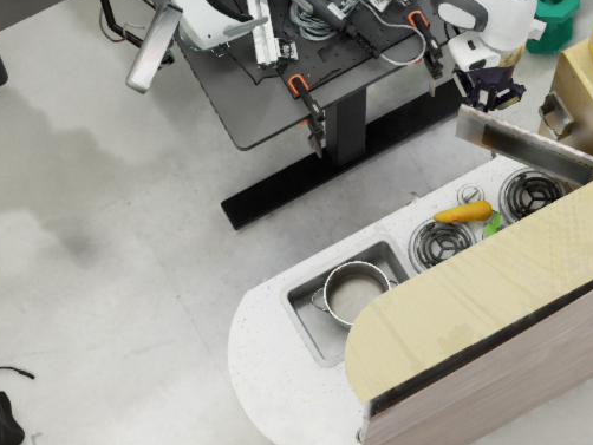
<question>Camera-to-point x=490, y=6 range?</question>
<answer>The distance between the lens and point x=490, y=6 is 368 cm.</answer>
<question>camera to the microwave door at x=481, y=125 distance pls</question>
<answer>The microwave door at x=481, y=125 has a depth from the camera of 394 cm.</answer>
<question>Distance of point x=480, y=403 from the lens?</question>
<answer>The camera sees point x=480, y=403 at a depth of 429 cm.</answer>
